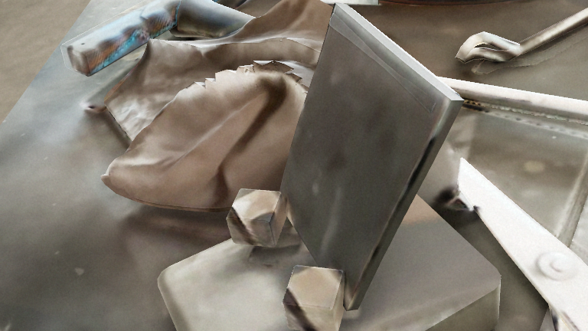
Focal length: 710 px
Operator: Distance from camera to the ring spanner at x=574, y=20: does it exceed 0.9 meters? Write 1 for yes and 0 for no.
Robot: 0
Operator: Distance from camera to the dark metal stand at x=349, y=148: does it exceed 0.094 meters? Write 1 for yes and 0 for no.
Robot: 1
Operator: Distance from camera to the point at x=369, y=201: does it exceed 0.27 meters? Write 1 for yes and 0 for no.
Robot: 0
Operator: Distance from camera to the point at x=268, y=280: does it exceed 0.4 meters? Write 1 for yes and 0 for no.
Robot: 0
